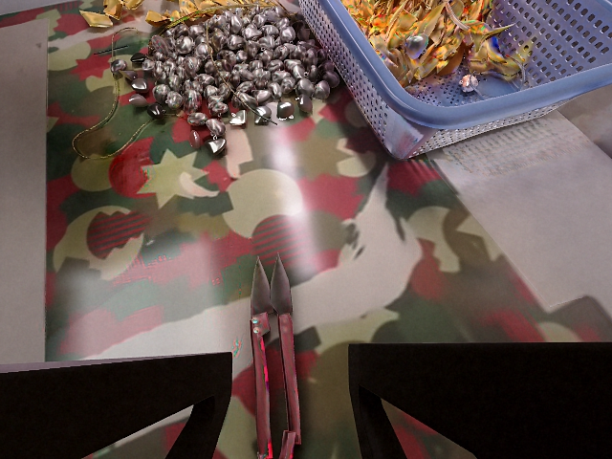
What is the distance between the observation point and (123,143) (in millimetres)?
194

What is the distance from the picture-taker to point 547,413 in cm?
1.6

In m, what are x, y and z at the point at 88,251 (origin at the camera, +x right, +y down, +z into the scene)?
(-0.146, 0.015, 0.159)

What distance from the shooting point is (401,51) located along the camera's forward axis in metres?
0.192

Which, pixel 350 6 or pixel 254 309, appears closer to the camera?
pixel 254 309

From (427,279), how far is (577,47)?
21.9 cm

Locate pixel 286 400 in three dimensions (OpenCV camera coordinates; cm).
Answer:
(-1.0, 9.0, 12.4)

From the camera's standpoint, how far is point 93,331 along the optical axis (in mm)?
141

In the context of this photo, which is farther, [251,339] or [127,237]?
[127,237]

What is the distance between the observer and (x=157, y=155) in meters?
0.189

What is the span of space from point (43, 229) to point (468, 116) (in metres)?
0.275

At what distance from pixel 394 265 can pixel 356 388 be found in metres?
0.103

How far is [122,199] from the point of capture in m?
0.174

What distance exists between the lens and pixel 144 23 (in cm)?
25.5

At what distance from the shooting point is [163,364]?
1.65 inches

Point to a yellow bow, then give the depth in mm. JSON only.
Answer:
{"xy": [99, 20], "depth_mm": 244}

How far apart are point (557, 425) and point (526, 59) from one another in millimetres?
306

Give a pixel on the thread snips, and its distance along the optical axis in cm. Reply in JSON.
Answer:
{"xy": [260, 290], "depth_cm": 14.7}

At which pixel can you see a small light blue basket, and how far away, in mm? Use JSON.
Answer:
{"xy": [462, 120], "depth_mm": 120}

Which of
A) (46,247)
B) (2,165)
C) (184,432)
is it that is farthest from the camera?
(2,165)
